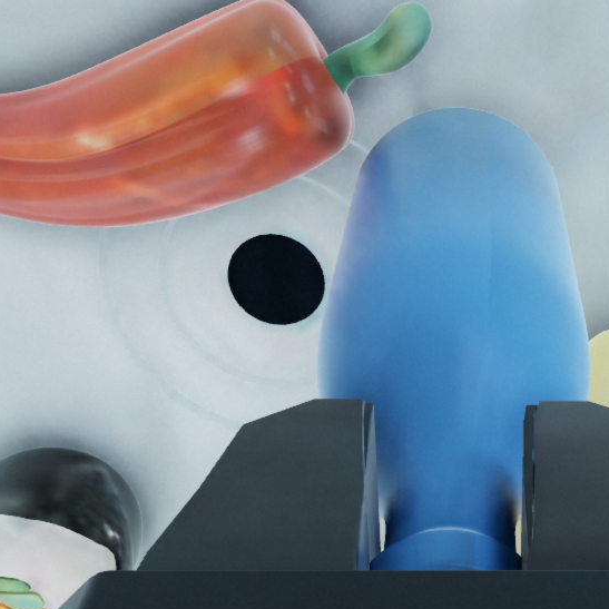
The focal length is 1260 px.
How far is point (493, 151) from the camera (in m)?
0.17
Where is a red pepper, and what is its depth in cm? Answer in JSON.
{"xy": [226, 74], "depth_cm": 17.8}
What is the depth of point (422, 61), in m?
0.20
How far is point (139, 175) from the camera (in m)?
0.19
